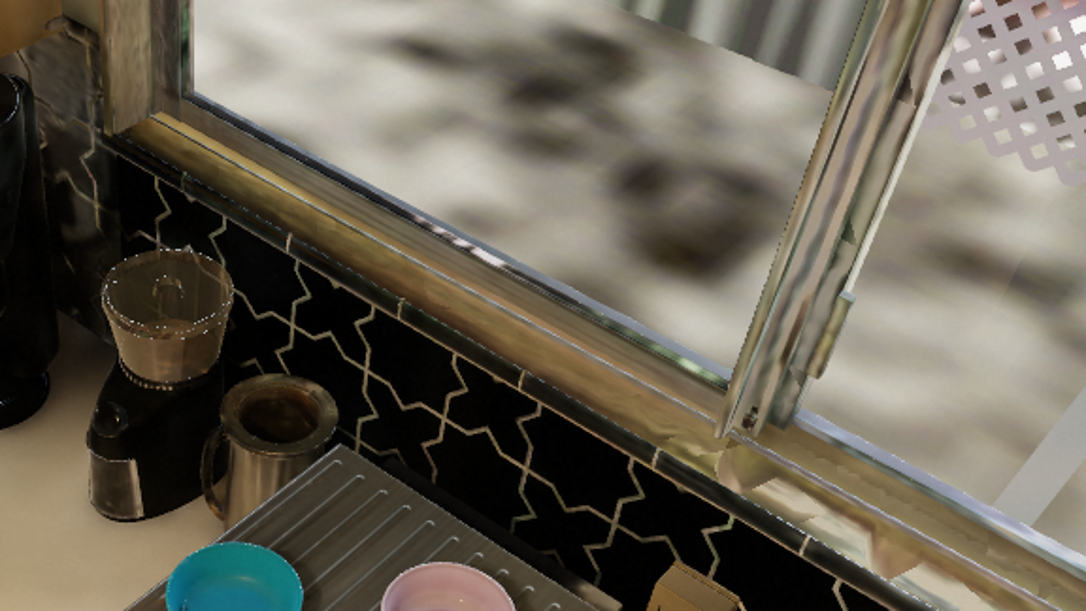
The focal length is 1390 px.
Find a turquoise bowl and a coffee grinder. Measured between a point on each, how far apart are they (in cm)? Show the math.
Turquoise bowl: pixel (229, 596), depth: about 122.6 cm
Coffee grinder: pixel (191, 291), depth: about 152.2 cm
Offset in the image plane: about 31.3 cm
Depth offset = 152.2 - 122.6 = 29.6 cm
Straight-line distance = sqrt(offset in the image plane^2 + depth offset^2) = sqrt(31.3^2 + 29.6^2) = 43.1 cm
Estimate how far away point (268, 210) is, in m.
1.52
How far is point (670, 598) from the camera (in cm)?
133.0
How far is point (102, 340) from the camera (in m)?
1.85
